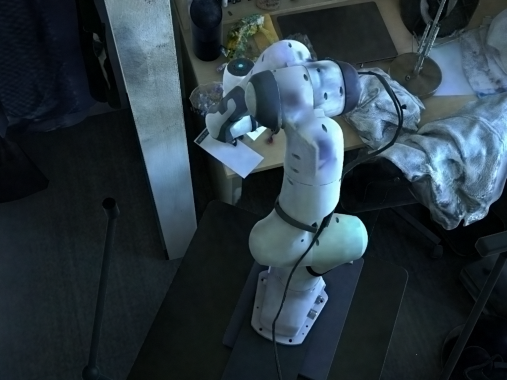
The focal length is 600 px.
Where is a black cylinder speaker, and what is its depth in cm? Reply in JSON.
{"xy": [208, 11], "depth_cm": 185.8}
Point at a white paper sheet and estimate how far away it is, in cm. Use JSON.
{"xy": [236, 158], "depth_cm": 180.0}
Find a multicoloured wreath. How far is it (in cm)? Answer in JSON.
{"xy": [240, 27], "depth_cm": 195.8}
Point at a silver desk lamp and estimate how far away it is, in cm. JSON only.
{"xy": [424, 74], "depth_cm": 193.2}
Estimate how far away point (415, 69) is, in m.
1.871
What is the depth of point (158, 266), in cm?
242.3
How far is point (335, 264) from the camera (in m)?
1.294
